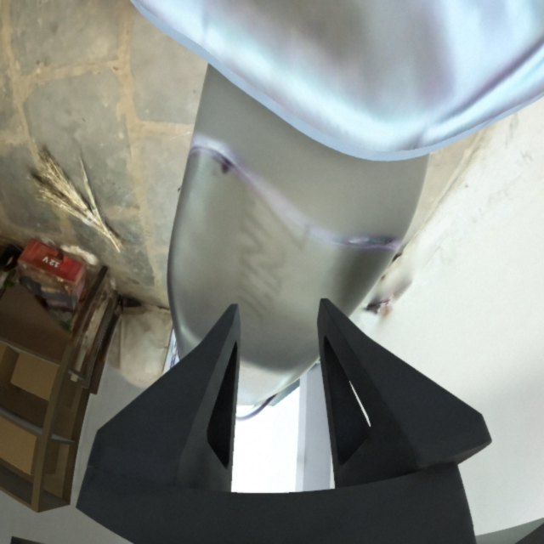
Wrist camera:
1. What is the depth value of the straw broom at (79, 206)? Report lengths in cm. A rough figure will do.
134 cm.
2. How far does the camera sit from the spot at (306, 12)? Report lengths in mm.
77 mm.
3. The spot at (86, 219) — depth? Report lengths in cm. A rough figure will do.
144 cm.
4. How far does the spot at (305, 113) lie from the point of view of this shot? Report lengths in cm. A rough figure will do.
13 cm.
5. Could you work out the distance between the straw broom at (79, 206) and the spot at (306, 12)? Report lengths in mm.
1747 mm.
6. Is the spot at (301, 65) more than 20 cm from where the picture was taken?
No.
